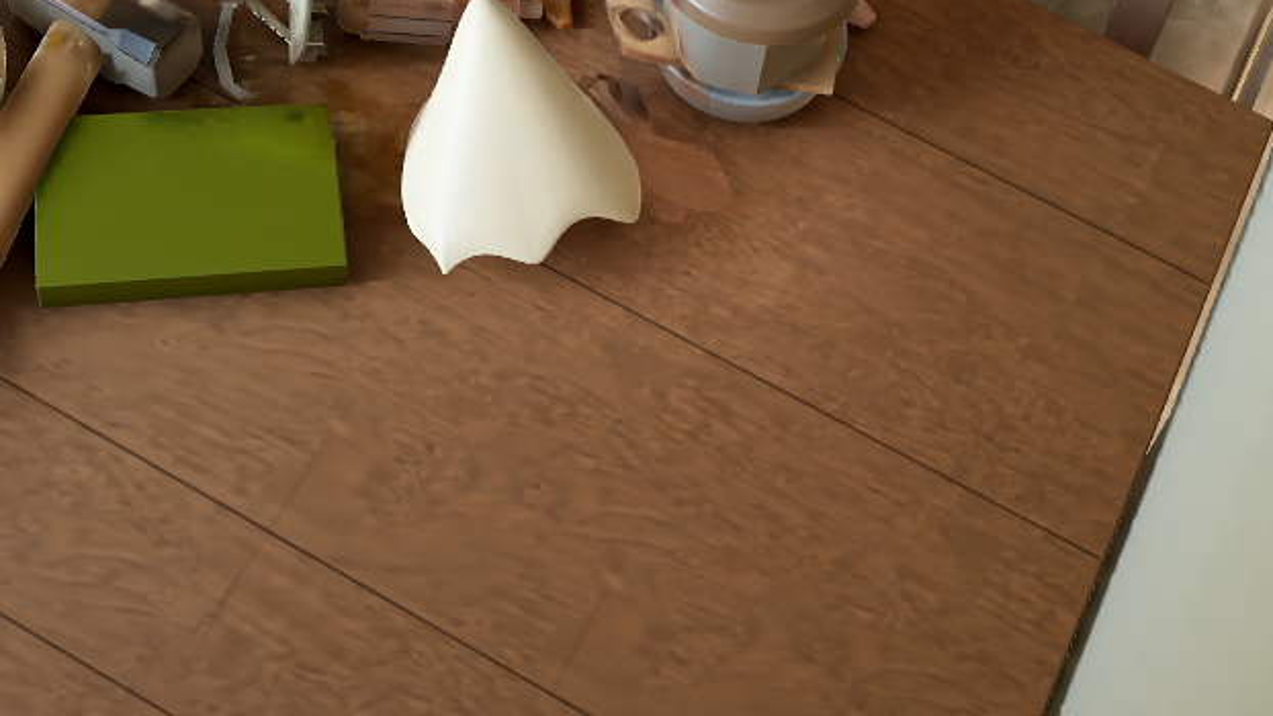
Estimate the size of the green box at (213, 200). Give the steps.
True span ≈ 15.0 cm
Edge pixels: (34, 214), (339, 191)
Apparent span = √((339 − 34)² + (214 − 191)²) = 306 px
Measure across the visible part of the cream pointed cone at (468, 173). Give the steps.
True span ≈ 11.1 cm
Edge pixels: (407, 219), (580, 90)
Apparent span = √((580 − 407)² + (219 − 90)²) = 216 px
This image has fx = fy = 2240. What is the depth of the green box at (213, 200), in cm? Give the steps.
Depth = focal length × true span / apparent span = 2240 × 15.0 / 306 = 109.8 cm
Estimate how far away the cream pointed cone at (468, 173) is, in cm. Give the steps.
Depth = focal length × true span / apparent span = 2240 × 11.1 / 216 = 115.1 cm
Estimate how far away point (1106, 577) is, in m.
1.154
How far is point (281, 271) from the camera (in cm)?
112.1
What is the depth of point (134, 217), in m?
1.124
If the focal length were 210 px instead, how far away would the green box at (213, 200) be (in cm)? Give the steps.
Depth = focal length × true span / apparent span = 210 × 15.0 / 306 = 10.3 cm
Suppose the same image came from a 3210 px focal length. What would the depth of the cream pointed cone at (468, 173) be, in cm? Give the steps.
Depth = focal length × true span / apparent span = 3210 × 11.1 / 216 = 165.0 cm
